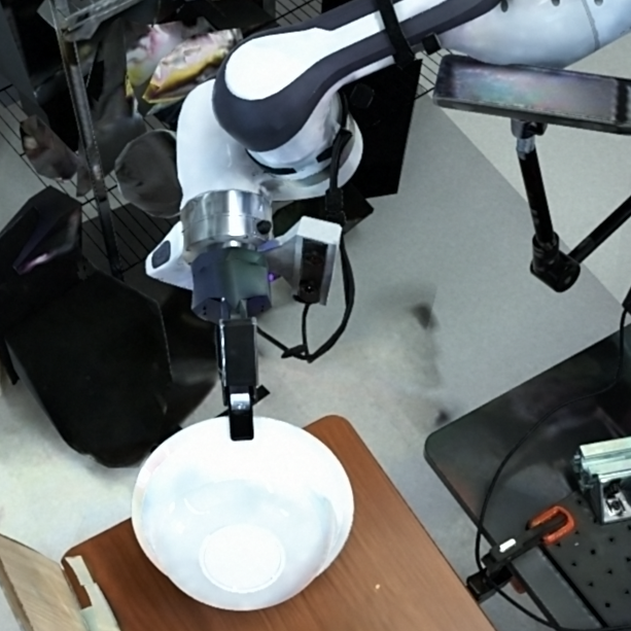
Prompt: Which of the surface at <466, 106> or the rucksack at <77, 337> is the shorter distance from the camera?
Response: the surface at <466, 106>

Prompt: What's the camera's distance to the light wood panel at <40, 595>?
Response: about 0.87 meters

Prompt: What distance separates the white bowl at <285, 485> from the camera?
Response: about 0.85 meters

